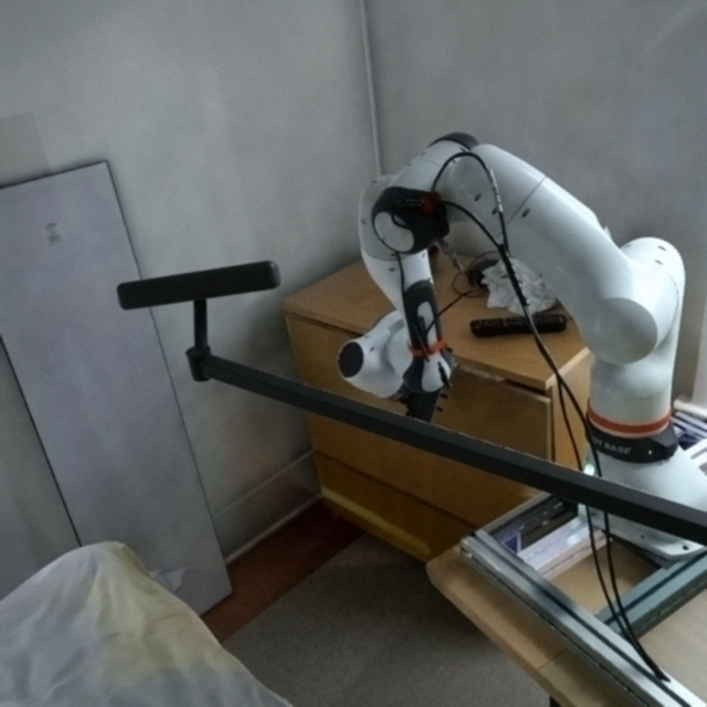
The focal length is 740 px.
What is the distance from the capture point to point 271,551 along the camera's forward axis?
2.243 metres

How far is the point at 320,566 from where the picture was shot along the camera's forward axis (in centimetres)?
216.5

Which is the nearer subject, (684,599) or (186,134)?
(684,599)

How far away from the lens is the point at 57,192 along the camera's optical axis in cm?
156.3

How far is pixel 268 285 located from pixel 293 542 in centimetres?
165.2

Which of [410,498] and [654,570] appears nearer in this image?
[654,570]

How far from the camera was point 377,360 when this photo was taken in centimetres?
139.8

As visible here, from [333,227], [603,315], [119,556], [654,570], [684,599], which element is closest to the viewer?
[603,315]

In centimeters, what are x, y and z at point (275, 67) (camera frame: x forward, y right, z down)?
(189.0, -19.9, -73.0)

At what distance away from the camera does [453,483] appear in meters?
1.825

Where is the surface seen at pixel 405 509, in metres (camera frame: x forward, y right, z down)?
(2.012, 0.143, 0.426)

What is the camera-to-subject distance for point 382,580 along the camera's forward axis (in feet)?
6.811

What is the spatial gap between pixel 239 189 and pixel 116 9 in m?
0.505

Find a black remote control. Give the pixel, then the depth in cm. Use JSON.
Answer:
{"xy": [502, 324], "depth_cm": 166.4}

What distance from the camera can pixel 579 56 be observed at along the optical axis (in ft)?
5.502

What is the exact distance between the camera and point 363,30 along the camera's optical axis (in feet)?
6.764

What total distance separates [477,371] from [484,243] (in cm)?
46.4

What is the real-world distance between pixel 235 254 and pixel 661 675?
143.5 centimetres
